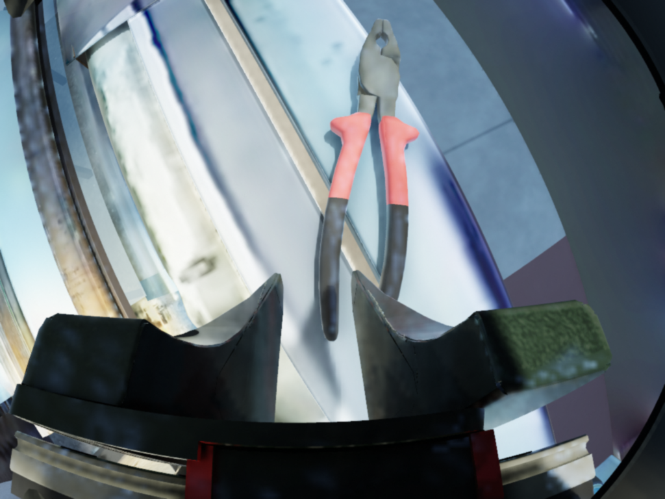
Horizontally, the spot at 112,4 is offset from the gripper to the left.
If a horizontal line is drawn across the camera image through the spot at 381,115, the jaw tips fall below it.
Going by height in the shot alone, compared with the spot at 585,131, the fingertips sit lower.
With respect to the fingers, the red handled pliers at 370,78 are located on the right.
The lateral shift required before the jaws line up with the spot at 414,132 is 0.06m to the right.
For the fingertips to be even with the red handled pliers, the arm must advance 0.11m.
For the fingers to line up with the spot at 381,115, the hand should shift 0.04m to the right.
